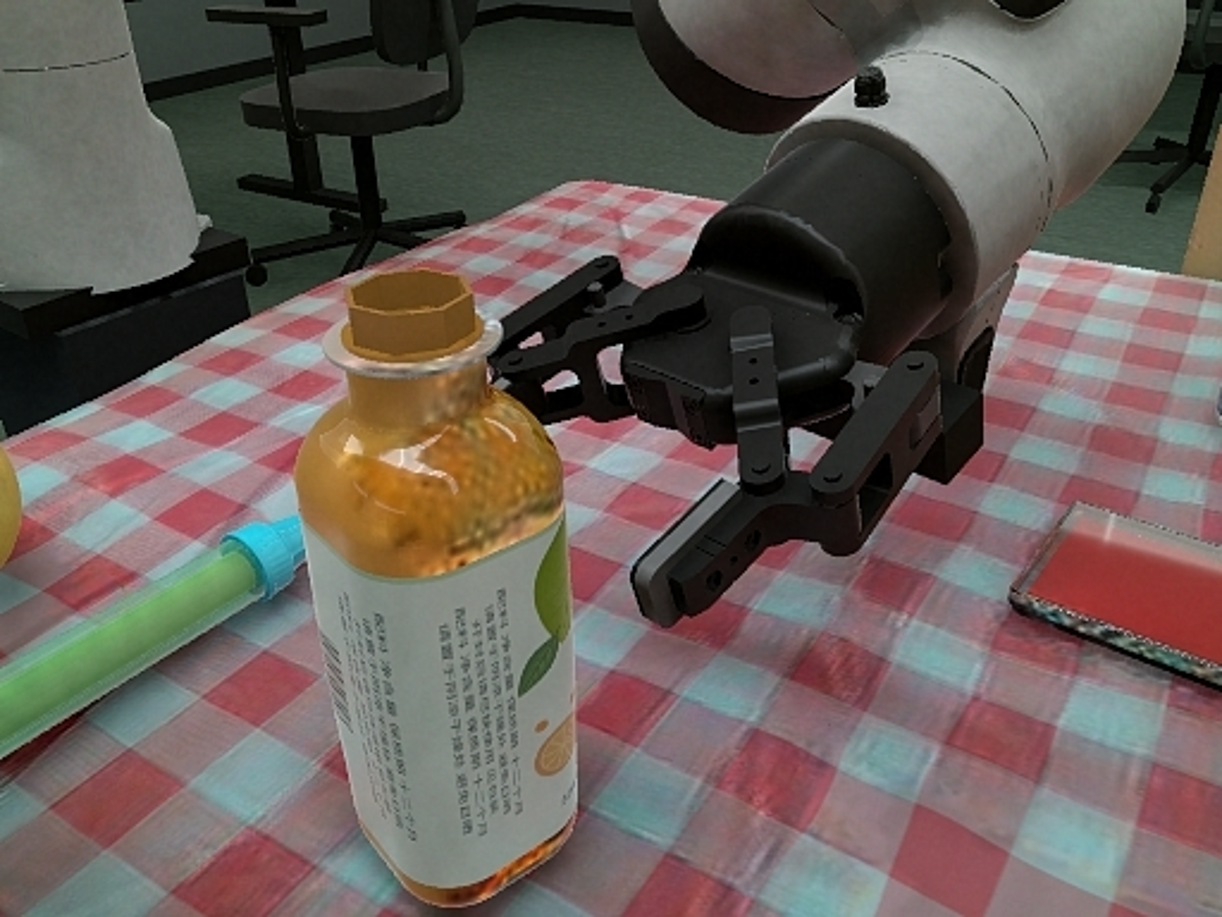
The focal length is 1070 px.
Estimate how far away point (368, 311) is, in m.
0.237
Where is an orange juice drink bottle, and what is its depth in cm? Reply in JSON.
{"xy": [428, 442], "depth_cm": 24.7}
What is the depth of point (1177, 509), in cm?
49.9
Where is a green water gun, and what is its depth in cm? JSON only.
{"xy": [106, 655], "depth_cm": 38.2}
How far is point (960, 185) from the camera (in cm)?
33.2
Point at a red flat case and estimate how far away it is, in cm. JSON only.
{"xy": [1096, 552], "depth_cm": 44.6}
